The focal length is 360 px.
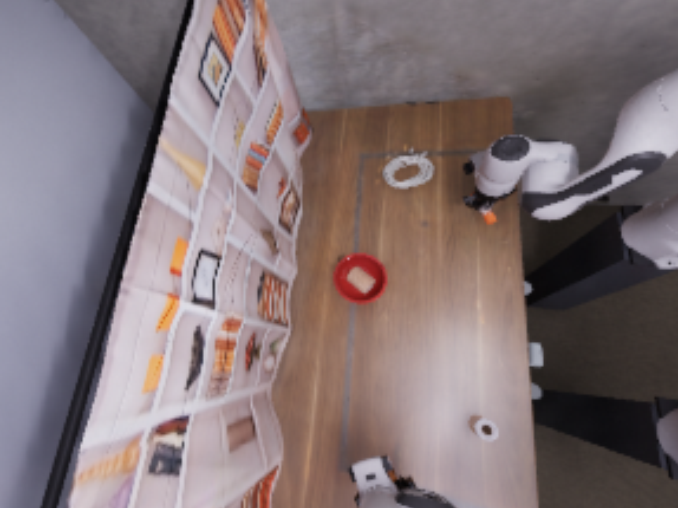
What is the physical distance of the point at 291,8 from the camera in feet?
3.463

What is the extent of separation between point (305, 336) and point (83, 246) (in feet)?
3.091

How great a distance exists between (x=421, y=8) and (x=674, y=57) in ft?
2.367

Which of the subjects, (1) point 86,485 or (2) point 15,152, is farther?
(2) point 15,152

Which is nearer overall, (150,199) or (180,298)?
(150,199)

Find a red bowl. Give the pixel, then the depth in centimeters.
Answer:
(374, 270), 130.9 centimeters

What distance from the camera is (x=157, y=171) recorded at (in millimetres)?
511

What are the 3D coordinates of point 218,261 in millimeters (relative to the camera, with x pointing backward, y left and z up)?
(-754, 274, -13)

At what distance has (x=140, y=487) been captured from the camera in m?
0.554

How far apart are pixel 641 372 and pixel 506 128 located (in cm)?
125.5

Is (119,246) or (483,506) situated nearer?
(119,246)

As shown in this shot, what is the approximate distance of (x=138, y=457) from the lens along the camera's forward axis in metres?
0.543

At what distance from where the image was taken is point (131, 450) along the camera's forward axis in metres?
0.523

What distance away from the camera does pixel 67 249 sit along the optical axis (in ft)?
3.842

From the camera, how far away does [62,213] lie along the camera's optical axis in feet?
3.725

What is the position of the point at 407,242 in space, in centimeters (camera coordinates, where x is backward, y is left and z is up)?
(-133.8, -18.7, 5.2)

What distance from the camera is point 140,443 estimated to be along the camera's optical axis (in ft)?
1.788

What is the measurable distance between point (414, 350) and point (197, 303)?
772 mm
